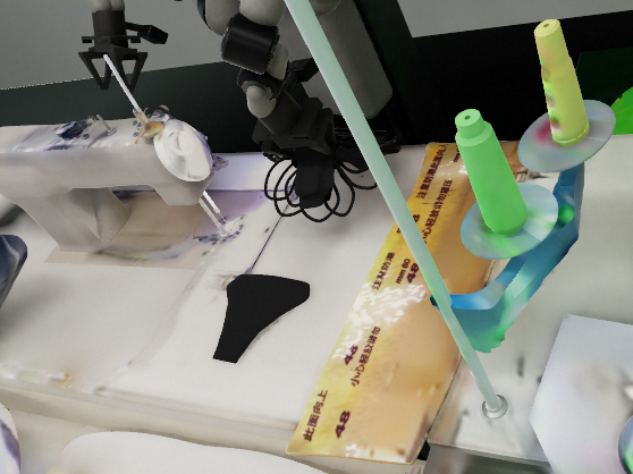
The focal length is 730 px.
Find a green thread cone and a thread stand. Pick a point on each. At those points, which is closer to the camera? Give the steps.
Green thread cone: pixel (495, 172), depth ≈ 69.9 cm
Thread stand: pixel (560, 227), depth ≈ 78.0 cm
Depths: 69.9 < 78.0
Closer: green thread cone
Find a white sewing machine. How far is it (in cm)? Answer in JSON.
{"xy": [55, 176], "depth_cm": 123.2}
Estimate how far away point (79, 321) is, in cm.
124.0
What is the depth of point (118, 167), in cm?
114.4
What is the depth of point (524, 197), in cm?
78.3
